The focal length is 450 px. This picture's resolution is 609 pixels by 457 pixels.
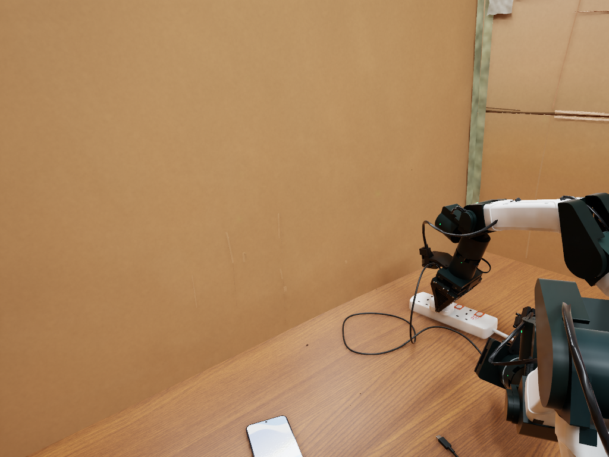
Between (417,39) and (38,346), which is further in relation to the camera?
(417,39)

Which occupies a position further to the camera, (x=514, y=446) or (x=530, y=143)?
(x=530, y=143)

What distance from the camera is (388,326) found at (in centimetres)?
107.8

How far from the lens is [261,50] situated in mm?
880

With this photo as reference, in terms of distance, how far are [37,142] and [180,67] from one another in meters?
0.266

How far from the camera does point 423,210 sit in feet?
4.283

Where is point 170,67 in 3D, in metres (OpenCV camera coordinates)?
(-0.232, -0.280, 0.778)

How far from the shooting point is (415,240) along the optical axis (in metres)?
1.316

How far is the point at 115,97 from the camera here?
2.406ft

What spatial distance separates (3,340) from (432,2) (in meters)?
1.178

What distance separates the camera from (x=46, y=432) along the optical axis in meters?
0.782

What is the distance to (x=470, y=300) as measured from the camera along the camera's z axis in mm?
1170

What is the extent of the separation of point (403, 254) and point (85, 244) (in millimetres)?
853

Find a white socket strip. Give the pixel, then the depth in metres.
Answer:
(474, 320), 1.029 metres

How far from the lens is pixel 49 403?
30.50 inches

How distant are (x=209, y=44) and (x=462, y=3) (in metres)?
0.767

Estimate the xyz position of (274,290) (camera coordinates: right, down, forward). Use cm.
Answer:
(-6.9, 14.2, 103.5)

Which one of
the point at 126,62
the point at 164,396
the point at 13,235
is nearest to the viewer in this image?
the point at 13,235
